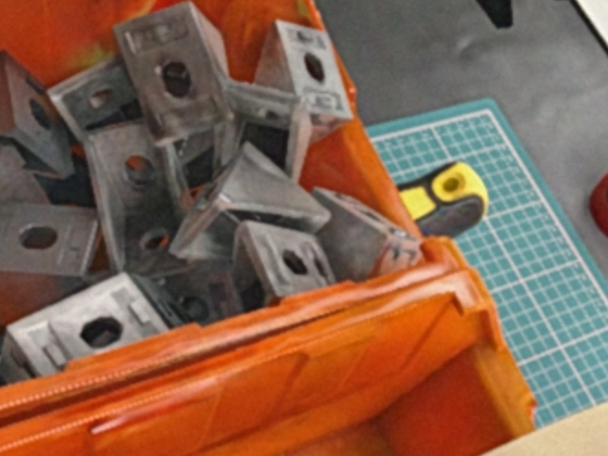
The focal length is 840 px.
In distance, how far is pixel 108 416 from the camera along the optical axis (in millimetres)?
140

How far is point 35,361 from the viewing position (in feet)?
0.546

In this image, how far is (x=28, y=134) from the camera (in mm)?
196

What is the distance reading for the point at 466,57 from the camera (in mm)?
635

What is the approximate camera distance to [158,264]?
203 mm

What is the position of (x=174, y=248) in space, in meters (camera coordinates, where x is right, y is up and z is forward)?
(-0.028, -0.005, 0.192)

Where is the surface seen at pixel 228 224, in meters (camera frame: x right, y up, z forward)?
(-0.018, 0.000, 0.211)

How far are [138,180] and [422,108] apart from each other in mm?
406

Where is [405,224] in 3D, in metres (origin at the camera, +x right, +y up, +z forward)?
(0.028, 0.001, 0.228)

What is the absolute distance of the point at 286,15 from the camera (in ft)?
0.795

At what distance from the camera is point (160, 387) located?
14.5 cm

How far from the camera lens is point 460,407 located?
0.209 meters

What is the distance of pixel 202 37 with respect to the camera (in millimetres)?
197
